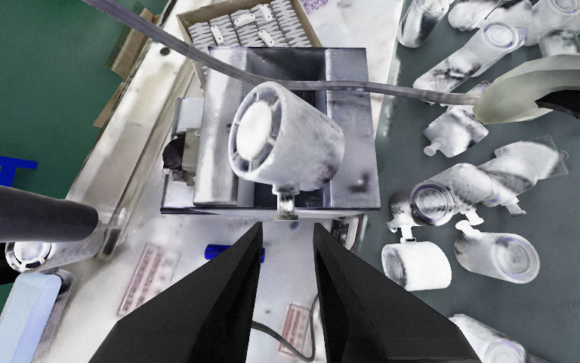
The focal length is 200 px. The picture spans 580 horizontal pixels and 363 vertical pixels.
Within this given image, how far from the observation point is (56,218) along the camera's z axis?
5.27 inches

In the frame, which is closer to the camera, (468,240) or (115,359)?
(115,359)

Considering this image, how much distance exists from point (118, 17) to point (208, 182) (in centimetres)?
8.4

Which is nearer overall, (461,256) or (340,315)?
(340,315)

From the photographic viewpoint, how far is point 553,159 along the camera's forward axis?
0.244 m

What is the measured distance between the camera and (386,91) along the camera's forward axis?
12.3 cm

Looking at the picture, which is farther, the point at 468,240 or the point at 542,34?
the point at 542,34

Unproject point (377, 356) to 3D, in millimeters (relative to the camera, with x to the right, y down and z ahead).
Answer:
(18, 36, 40)

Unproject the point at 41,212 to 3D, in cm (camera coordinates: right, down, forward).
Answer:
(-15.9, 2.0, 12.6)

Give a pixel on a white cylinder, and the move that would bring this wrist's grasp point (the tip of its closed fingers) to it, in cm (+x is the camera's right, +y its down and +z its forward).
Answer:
(474, 54), offset (28.1, -22.1, 18.1)

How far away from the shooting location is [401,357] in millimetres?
36

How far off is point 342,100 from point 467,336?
0.954ft

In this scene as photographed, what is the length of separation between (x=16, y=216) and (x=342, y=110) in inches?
8.28

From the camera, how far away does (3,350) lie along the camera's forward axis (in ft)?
0.662

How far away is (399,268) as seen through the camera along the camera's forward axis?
0.740ft

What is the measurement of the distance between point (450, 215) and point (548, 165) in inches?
5.84

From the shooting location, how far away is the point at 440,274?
0.707ft

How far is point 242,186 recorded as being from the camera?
0.456 ft
